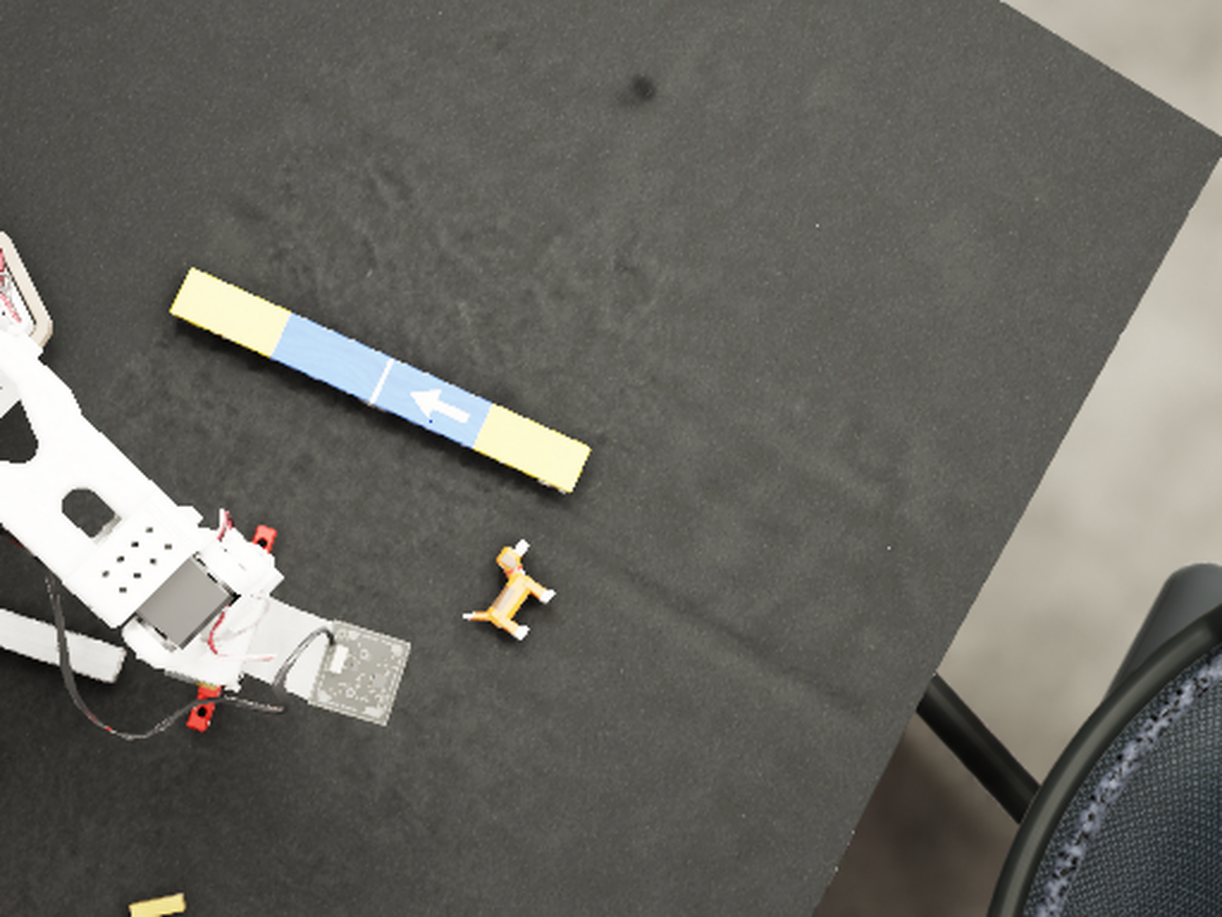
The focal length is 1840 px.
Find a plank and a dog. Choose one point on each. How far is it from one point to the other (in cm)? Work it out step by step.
Plank: pixel (337, 361), depth ≈ 97.0 cm
Dog: pixel (509, 559), depth ≈ 97.2 cm
Gap in the image plane ≈ 13.8 cm
Depth gap = 97.2 − 97.0 = 0.2 cm
Total distance = √(gap in the image plane² + depth gap²) = √(13.8² + 0.2²) = 13.8 cm
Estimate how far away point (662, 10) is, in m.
1.029
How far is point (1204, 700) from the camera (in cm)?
121.8
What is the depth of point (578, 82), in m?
1.019
